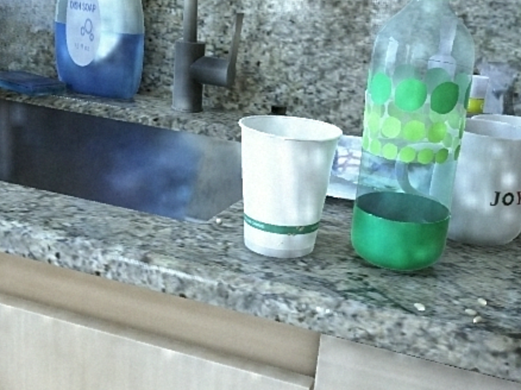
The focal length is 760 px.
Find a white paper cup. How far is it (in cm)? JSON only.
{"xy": [288, 145], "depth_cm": 61.3}
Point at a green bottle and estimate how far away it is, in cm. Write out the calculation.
Pixel: (412, 87)
Edge pixels: (364, 125), (461, 138)
Apparent size = √((461 − 364)² + (138 − 125)²) = 98 px
True size ≈ 7.9 cm
Depth = focal length × true size / apparent size = 760 × 7.9 / 98 = 61.3 cm
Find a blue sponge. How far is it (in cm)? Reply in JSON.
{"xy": [20, 80], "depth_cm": 120.2}
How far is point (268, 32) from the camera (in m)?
1.175
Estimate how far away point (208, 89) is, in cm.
123.4
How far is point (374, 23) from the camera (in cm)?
111.9
